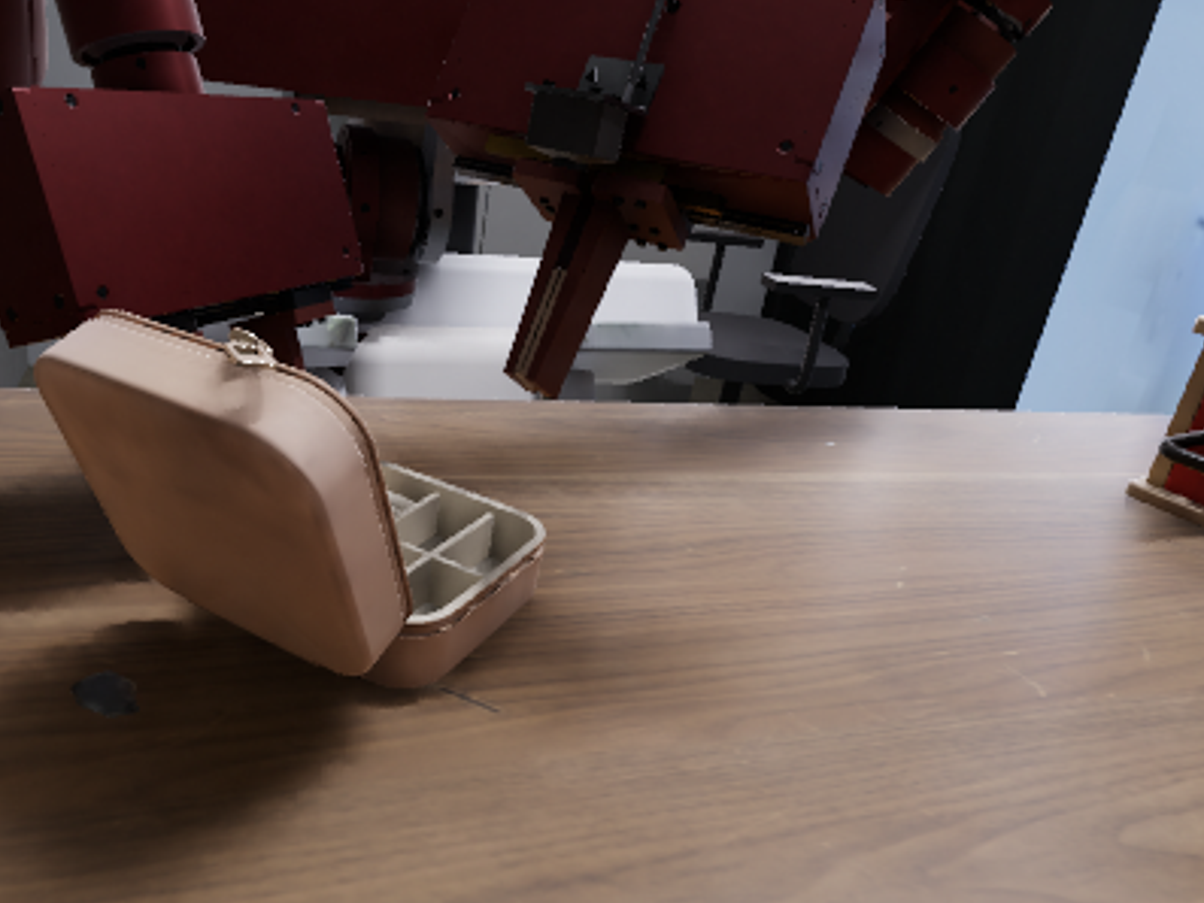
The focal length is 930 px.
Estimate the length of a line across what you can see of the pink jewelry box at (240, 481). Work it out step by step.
True size ≈ 16.3 cm
Endpoints: (42, 352), (485, 640)
Size in the image = √((485 − 42)² + (640 − 352)²) = 528 px
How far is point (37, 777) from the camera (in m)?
0.247
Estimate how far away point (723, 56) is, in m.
0.300
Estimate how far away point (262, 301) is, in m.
0.361
